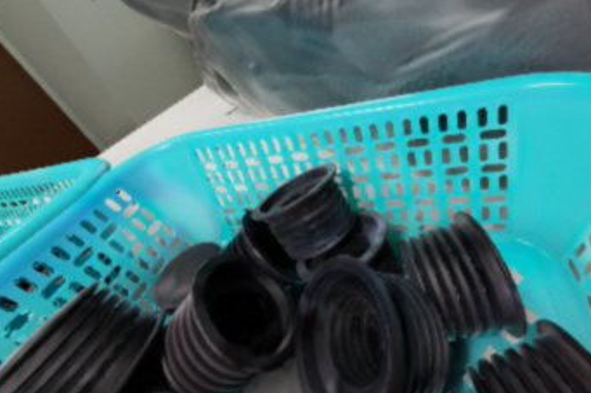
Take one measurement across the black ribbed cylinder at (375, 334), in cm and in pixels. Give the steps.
Real size ~ 4.0 cm
Edge pixels: (294, 334), (446, 334)
Size in pixels = 446 - 294 = 152 px
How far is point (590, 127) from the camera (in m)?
0.081
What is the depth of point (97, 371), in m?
0.067
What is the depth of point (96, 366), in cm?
6.6
